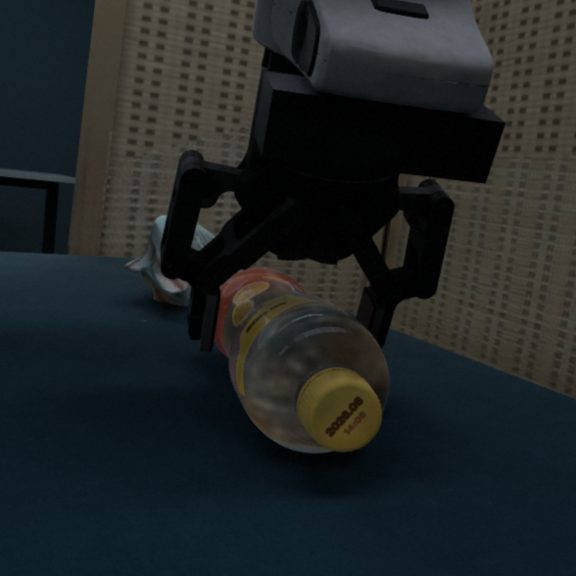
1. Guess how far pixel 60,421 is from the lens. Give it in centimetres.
roughly 33.8 centimetres
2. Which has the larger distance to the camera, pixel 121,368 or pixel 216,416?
pixel 121,368
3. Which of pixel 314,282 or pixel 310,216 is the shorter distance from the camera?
pixel 310,216
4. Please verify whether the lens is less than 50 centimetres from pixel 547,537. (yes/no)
yes
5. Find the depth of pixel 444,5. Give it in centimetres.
roughly 27.8 centimetres
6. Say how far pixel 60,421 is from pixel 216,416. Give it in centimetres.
roughly 7.5 centimetres
